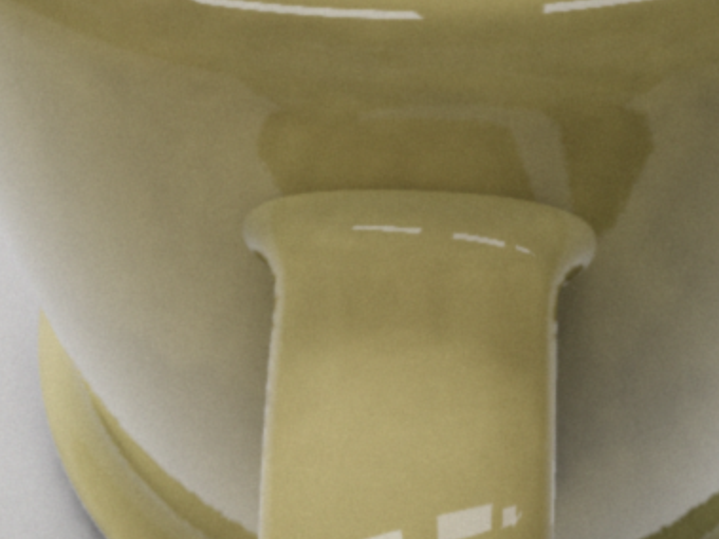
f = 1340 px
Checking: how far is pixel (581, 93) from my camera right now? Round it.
about 7 centimeters

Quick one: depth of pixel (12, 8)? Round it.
about 7 centimeters

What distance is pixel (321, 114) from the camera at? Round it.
about 7 centimeters

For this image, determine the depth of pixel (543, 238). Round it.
about 8 centimeters

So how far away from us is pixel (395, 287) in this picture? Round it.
about 7 centimeters

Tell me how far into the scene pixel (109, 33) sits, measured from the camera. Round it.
about 7 centimeters

